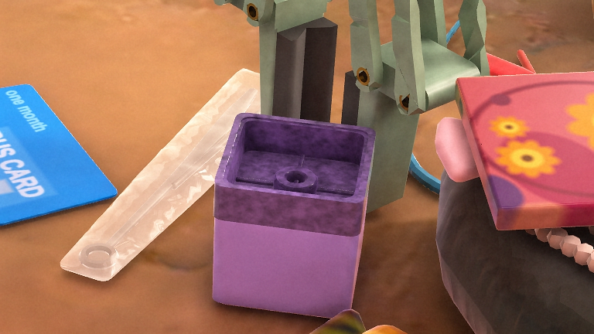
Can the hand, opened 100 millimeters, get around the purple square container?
Yes

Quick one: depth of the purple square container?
~496 millimeters

